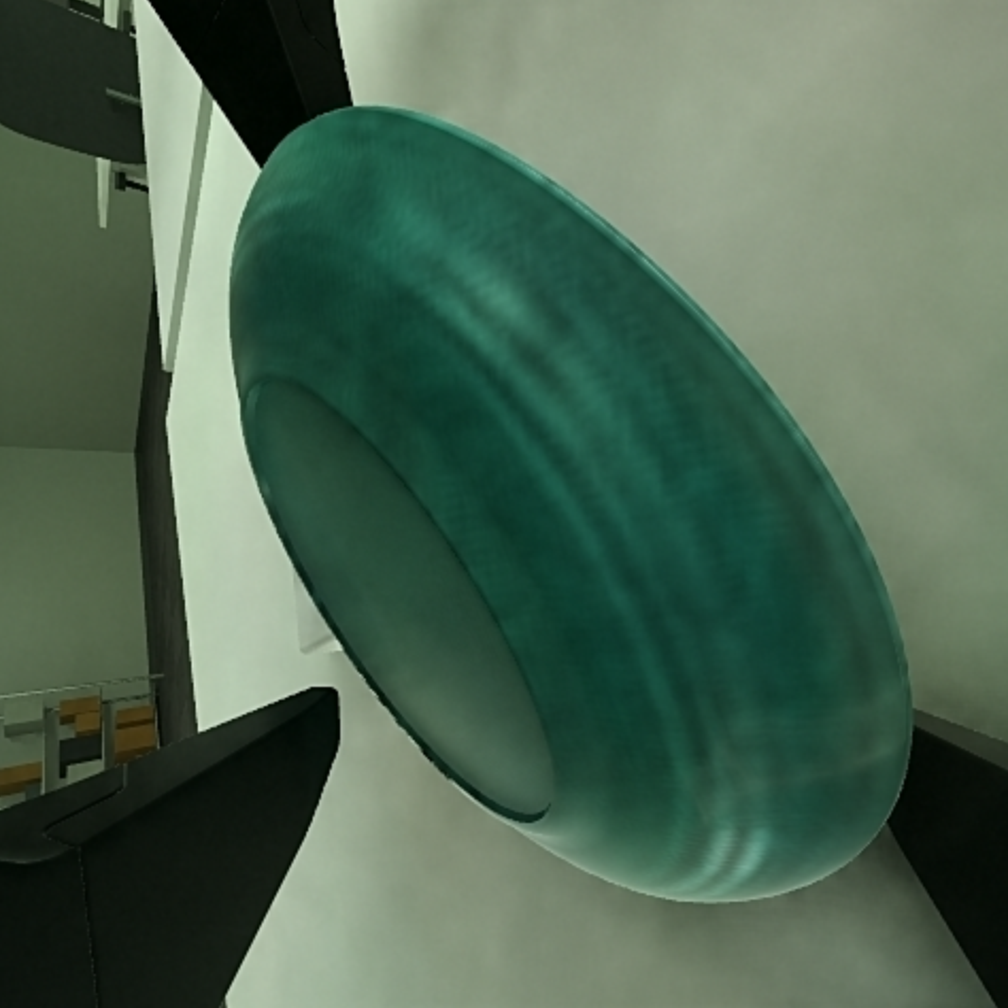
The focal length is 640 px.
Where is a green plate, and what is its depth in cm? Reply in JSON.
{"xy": [753, 719], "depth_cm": 8.1}
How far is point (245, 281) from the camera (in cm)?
11.7
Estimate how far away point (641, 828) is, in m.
0.10
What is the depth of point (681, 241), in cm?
15.0
